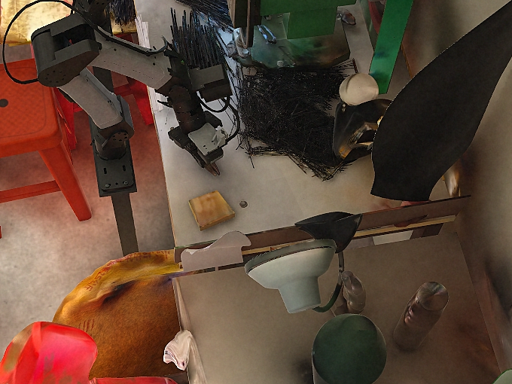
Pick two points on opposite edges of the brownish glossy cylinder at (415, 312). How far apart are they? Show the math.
Real size ≈ 6.2 cm
Opposite edges: (405, 306), (434, 325)
Size in the image = √((434 − 405)² + (325 − 306)²) = 35 px
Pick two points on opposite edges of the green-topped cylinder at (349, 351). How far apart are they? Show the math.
Real size ≈ 15.2 cm
Opposite edges: (313, 377), (380, 331)
Size in the image = √((380 − 313)² + (377 − 331)²) = 81 px
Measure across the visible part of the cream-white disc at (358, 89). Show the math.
Real size ≈ 8.4 cm
Opposite edges: (339, 89), (378, 89)
Size in the image = 378 − 339 = 39 px
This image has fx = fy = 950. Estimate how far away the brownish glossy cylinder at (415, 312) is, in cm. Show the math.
Distance from the camera = focal length × real size ÷ size in the image = 950 × 6.2 ÷ 35 = 168.3 cm
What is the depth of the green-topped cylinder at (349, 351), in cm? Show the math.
Distance from the camera = focal length × real size ÷ size in the image = 950 × 15.2 ÷ 81 = 178.3 cm
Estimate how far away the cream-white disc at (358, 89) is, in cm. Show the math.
Distance from the camera = focal length × real size ÷ size in the image = 950 × 8.4 ÷ 39 = 204.6 cm
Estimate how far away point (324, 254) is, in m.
1.635
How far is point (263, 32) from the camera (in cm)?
218.2
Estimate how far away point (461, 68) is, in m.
1.532
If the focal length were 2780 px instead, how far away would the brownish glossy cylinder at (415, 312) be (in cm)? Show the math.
Distance from the camera = focal length × real size ÷ size in the image = 2780 × 6.2 ÷ 35 = 492.5 cm
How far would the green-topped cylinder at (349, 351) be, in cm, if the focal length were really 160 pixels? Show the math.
Distance from the camera = focal length × real size ÷ size in the image = 160 × 15.2 ÷ 81 = 30.0 cm
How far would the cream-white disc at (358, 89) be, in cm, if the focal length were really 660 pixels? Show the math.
Distance from the camera = focal length × real size ÷ size in the image = 660 × 8.4 ÷ 39 = 142.2 cm
